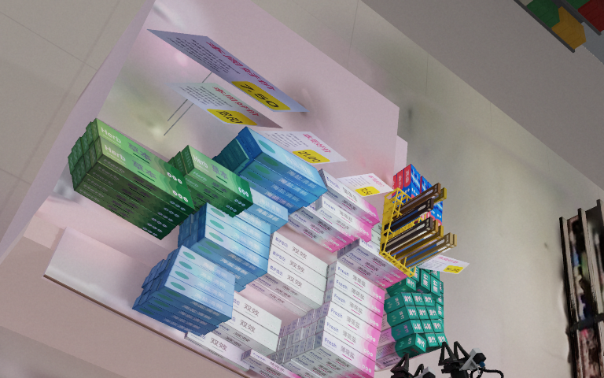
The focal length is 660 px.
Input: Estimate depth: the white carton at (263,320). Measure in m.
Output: 2.22 m
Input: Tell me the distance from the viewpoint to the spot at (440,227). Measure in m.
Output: 2.12 m
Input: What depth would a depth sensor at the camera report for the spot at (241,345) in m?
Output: 2.21 m
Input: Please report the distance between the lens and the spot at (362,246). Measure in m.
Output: 2.20 m
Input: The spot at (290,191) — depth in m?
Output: 2.08 m
